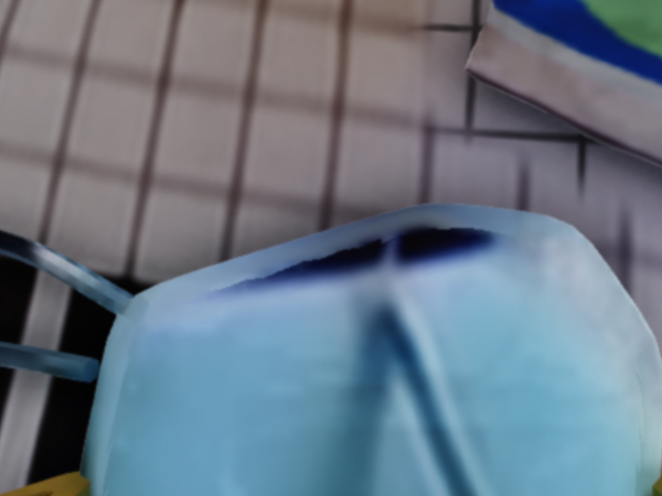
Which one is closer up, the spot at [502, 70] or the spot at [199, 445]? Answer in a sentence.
The spot at [199, 445] is nearer.
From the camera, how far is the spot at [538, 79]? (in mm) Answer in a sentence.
I'd say 96 mm.
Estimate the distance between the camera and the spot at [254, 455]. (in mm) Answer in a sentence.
I'd estimate 76 mm.
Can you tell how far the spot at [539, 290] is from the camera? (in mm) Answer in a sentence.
That's 80 mm.
